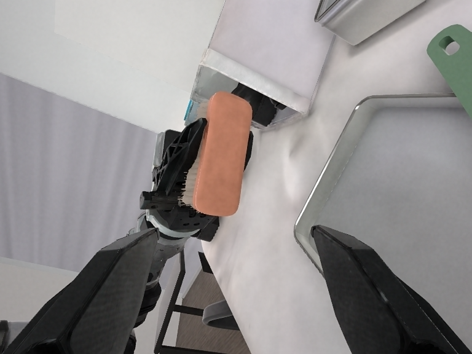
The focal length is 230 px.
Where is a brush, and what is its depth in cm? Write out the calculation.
Location: (230, 134)
Opposite edges: (206, 213), (228, 92)
Size in pixels = √((228 - 206)² + (213 - 92)²) = 123 px
Real size ≈ 8.7 cm
Distance from the camera = focal length · real size / size in pixels = 230 · 8.7 / 123 = 16.3 cm
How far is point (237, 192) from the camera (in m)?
0.17
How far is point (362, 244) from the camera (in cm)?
6.8
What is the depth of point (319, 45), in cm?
35.3
